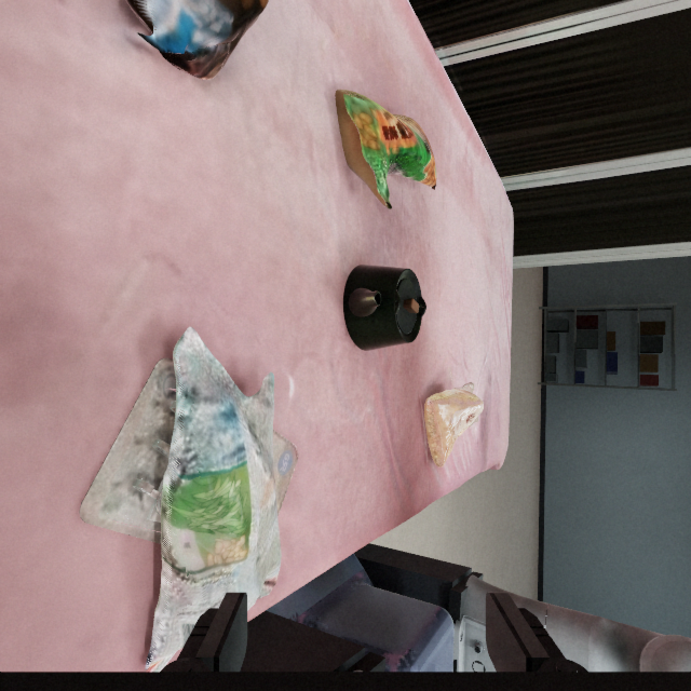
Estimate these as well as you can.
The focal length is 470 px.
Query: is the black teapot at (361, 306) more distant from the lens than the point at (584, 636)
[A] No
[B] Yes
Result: [A]
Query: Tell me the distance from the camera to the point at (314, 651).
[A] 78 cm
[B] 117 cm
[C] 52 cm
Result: [C]
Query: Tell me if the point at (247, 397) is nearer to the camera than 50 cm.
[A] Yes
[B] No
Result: [A]
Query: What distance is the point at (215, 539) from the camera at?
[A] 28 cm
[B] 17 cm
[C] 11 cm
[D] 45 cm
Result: [A]
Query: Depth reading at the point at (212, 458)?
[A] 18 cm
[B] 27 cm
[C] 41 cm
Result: [B]
